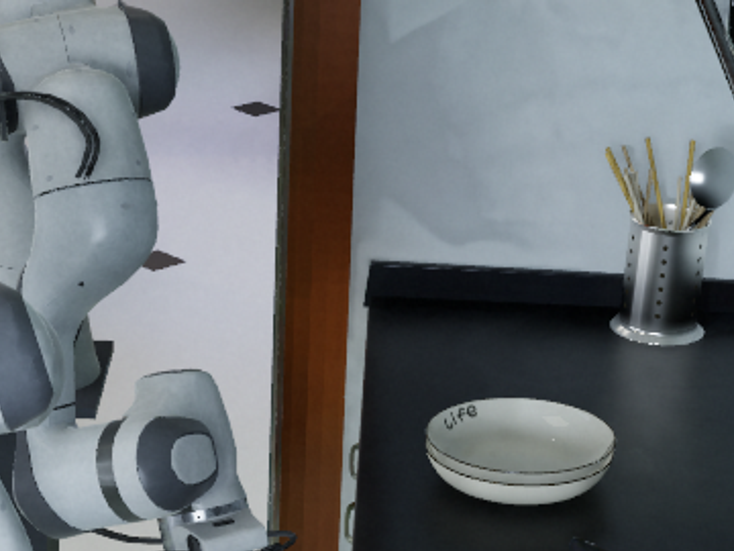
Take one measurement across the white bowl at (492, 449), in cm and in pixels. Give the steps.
Actual size: about 19.9 cm
Opposite edges: (428, 440), (615, 440)
Size in pixels = 615 - 428 = 187 px
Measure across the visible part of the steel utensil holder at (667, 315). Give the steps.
Actual size: about 17.6 cm
Opposite edges: (655, 344), (665, 204)
Size in pixels = sqrt((665 - 655)^2 + (344 - 204)^2) = 140 px
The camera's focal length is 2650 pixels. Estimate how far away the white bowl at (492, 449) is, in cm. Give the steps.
Distance = focal length * actual size / size in pixels = 2650 * 19.9 / 187 = 282.0 cm
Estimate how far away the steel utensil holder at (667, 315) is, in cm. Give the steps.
Distance = focal length * actual size / size in pixels = 2650 * 17.6 / 140 = 333.1 cm
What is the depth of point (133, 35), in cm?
247.7
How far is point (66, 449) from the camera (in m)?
2.425
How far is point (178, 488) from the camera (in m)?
2.399
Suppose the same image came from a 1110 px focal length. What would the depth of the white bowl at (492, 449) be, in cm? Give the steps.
Distance = focal length * actual size / size in pixels = 1110 * 19.9 / 187 = 118.1 cm
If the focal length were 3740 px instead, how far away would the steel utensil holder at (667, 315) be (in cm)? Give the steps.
Distance = focal length * actual size / size in pixels = 3740 * 17.6 / 140 = 470.2 cm
